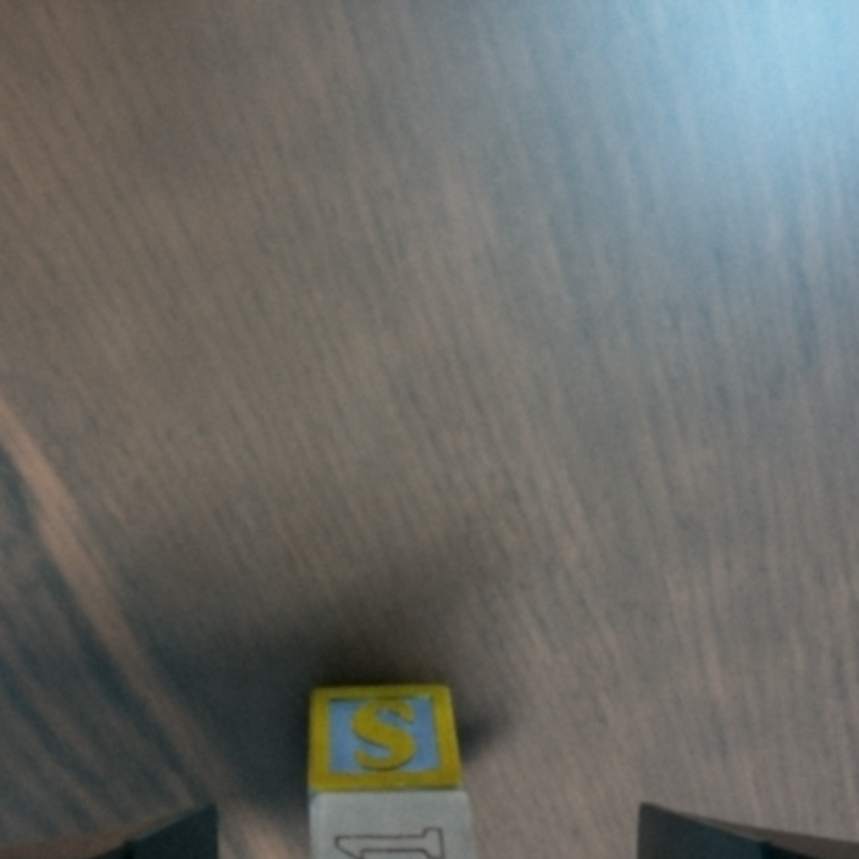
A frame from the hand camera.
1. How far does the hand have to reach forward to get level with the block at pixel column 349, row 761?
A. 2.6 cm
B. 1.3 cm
B.
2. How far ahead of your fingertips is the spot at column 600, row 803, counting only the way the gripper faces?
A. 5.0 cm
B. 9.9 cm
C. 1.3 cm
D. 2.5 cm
A.
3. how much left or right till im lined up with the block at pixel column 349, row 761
left 1.5 cm
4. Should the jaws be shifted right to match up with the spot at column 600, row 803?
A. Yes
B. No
A.
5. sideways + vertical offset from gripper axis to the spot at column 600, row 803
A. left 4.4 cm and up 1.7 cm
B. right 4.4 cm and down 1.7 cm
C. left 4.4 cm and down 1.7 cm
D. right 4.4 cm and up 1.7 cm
B.
